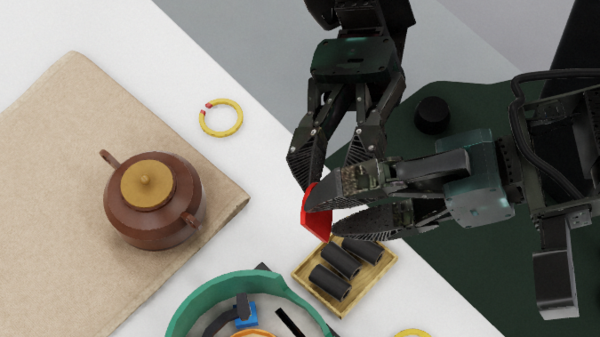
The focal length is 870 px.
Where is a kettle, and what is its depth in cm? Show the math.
Position in the image: (143, 188)
Edges: (103, 200), (206, 200)
Apparent span = 206 − 103 = 103 px
Physical span ≈ 11.8 cm
Depth = focal length × physical span ÷ apparent span = 870 × 11.8 ÷ 103 = 99.7 cm
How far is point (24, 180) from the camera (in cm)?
107.8
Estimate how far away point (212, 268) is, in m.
1.03
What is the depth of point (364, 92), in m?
0.82
